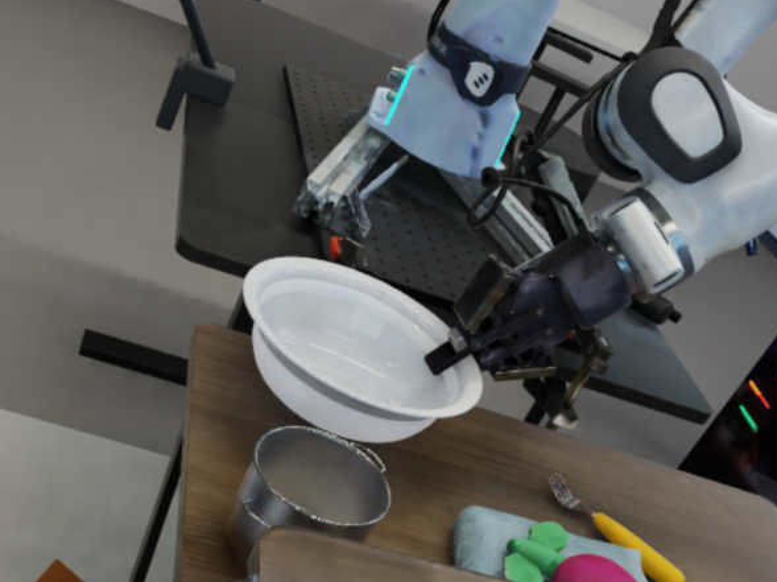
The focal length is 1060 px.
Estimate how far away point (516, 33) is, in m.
1.186
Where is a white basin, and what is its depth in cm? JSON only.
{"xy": [314, 356], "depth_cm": 91.4}
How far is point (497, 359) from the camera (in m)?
0.903
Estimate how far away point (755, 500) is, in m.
1.091
